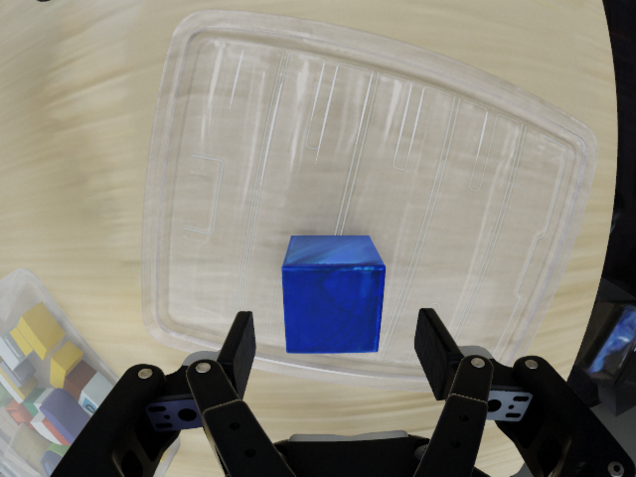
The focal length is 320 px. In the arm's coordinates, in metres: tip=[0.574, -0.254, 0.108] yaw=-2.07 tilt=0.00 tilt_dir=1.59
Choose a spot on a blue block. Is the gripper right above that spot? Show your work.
Blue block: at (315, 280)
Going straight down, the gripper lands at: (334, 310)
Error right in the picture ≈ -0.010 m
Error up in the picture ≈ 0.016 m
Picture right, in the arm's axes = (cos(yaw), sin(yaw)) = (cos(-2.07), sin(-2.07)) = (-0.479, -0.878)
Picture up, in the arm's axes = (-sin(yaw), cos(yaw)) = (0.878, -0.479)
Move = error right × picture right + error up × picture up = -0.010 × (-0.479, -0.878) + 0.016 × (0.878, -0.479) = (0.019, 0.001) m
Target = tip + move = (0.574, -0.254) + (0.019, 0.001) = (0.593, -0.253) m
Distance to move = √(0.019² + 0.001²) = 0.019 m
Lined up (within 0.02 m)? 0.019 < 0.02, so yes
